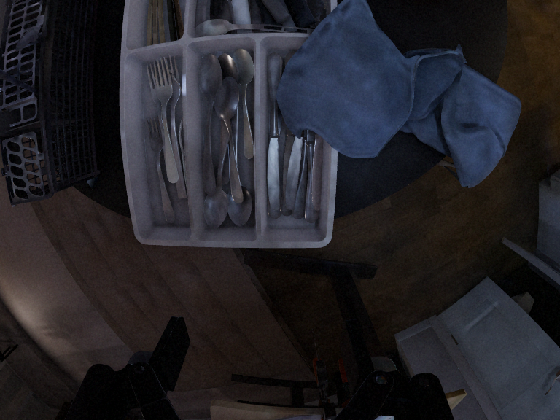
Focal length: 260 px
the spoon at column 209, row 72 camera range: 12.1 inches
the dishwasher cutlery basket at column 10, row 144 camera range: 8.1 inches
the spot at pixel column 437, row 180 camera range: 43.7 inches
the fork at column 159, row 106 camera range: 12.7 inches
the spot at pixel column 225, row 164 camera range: 13.9 inches
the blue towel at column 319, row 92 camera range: 10.9 inches
